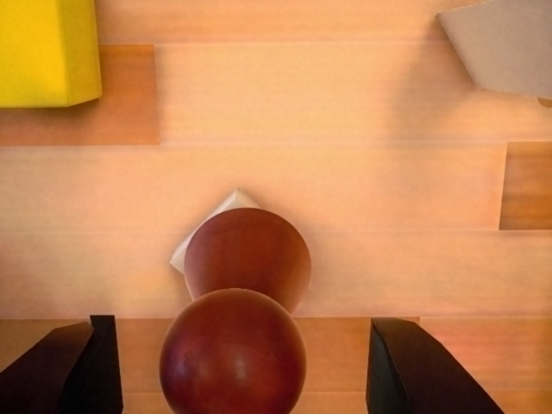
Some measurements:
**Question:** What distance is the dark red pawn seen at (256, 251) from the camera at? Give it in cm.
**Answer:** 15 centimetres

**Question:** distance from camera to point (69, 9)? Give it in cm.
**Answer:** 15 centimetres

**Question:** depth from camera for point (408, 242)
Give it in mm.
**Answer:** 188 millimetres

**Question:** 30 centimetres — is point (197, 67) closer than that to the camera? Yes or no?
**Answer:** yes

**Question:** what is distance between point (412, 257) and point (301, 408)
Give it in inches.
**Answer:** 3 inches

